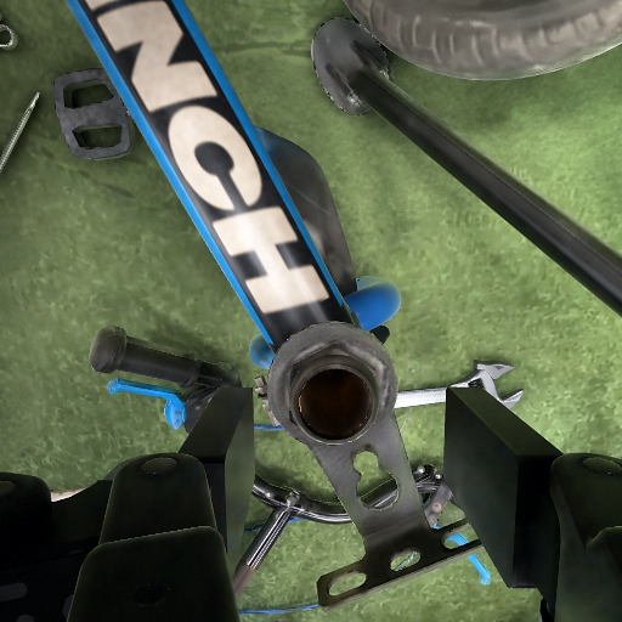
If you stretched a string from the black stand at (349, 77) straight to the spot at pixel (345, 157), how long would it be in cm? Round it. Say it as you would aloud.
Seven centimetres
the depth at the pedal at (80, 119) in cm? Round it. Say it as you would aloud.
Forty-two centimetres
Please identify which of the black stand at (349, 77) and the black handlebar at (112, 350) is nearest the camera.
The black handlebar
What's the spatial distance between the spot at pixel (129, 241) and the black handlebar at (112, 350) in cm? Round it. Say it as you would aloud.
Fourteen centimetres
I'm wondering how far the pedal at (80, 119) is from the spot at pixel (480, 422). I need it in cm. Round it. Say it as you would aloud.
Forty-five centimetres
